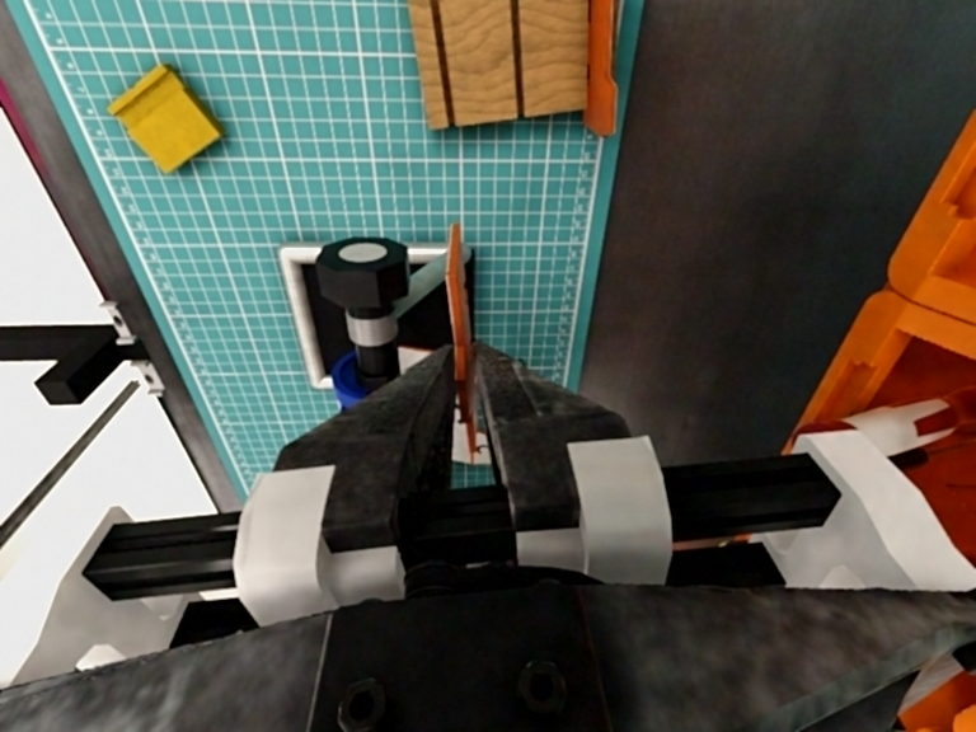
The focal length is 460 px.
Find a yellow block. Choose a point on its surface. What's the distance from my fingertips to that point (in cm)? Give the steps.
Where the fingertips would meet: at (463, 348), depth ~ 16.0 cm
Yellow block: at (159, 113), depth ~ 23.6 cm
Ahead = object depth - fingertip depth = 23.6 - 16.0 = 7.6 cm
Right of the fingertips ~ -15.8 cm
Down from the fingertips ~ -12.2 cm
Total distance = sqrt(ahead**2 + right**2 + down**2) = sqrt(7.6**2 + (-15.8)**2 + (-12.2)**2) = 21.4 cm
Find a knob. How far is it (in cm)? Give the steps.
Pixel: (348, 266)
Opposite edges: (317, 277), (410, 277)
Apparent size = 410 - 317 = 93 px
Actual size ~ 3.9 cm
Distance from the camera = focal length * actual size / apparent size = 460 * 3.9 / 93 = 19.3 cm
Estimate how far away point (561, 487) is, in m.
0.07
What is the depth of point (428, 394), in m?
0.11
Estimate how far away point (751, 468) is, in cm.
8.5
